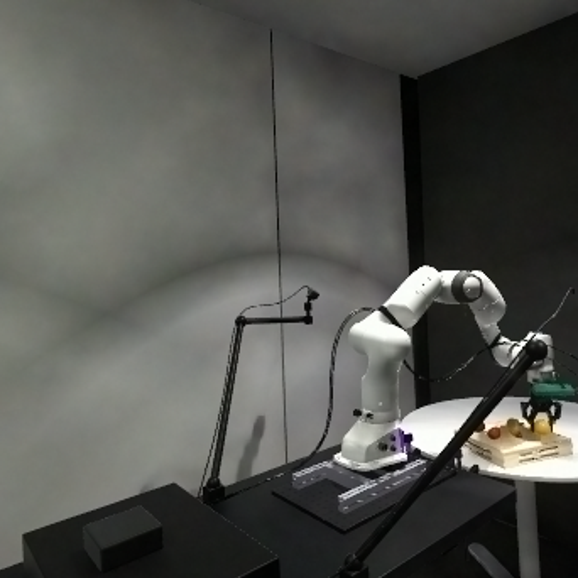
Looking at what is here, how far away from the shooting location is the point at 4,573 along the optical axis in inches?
48.49

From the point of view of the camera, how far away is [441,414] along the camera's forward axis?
2.33m

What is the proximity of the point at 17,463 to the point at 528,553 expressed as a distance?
1.96 meters

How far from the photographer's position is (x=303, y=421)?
260.3cm

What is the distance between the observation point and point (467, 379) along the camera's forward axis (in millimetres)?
2957

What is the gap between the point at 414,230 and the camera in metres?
3.13

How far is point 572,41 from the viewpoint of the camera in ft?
7.57

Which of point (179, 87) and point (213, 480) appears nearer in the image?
point (213, 480)

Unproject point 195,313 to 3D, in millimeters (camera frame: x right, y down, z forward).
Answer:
(-395, 100, 2242)

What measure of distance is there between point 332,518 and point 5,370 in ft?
3.99

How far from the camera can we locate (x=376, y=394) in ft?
4.92

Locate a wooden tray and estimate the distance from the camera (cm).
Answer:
(504, 457), 168.3 cm

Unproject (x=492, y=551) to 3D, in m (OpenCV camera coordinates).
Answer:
(1.021, 1.301, 2.559)

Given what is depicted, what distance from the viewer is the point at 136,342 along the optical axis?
209.2cm

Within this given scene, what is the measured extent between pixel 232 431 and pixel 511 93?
2.24m

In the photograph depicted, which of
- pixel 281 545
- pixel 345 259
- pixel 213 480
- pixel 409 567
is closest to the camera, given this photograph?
pixel 409 567

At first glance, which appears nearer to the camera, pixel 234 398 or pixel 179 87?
pixel 179 87

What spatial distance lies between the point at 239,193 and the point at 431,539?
5.407 ft
